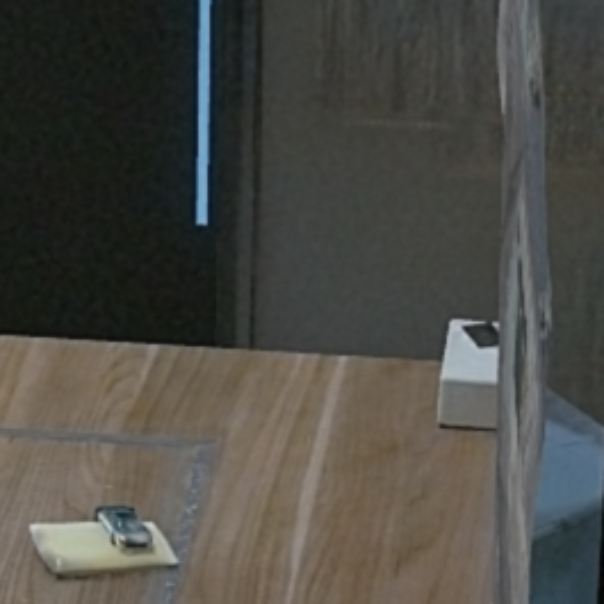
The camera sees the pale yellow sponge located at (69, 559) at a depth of 3.1 metres.
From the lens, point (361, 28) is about 4.7 metres away.
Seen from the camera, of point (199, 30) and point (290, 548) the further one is point (199, 30).
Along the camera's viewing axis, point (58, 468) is 3.3 metres out.
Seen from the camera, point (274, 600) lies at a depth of 3.1 metres.
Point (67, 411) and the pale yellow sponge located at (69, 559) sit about 0.3 metres from each other.
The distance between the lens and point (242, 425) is 3.4 metres.
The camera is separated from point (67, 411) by 3.4 metres.
